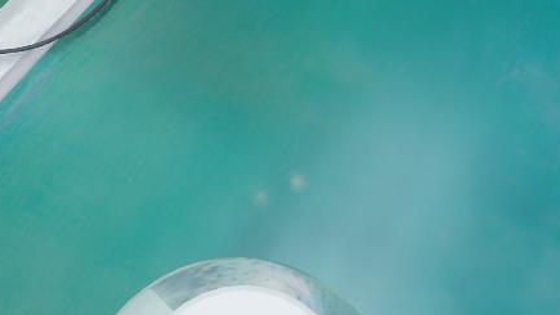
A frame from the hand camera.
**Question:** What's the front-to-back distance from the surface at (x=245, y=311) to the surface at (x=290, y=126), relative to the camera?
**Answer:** Approximately 22.3 cm.

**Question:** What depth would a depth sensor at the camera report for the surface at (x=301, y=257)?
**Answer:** Approximately 28.6 cm.

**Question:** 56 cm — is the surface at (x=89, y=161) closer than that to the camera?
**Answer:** Yes.

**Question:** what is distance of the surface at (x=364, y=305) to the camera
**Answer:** Approximately 27.7 cm.

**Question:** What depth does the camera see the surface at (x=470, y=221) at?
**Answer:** Approximately 29.9 cm.

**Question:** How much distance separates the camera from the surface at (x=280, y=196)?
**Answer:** Approximately 30.0 cm.

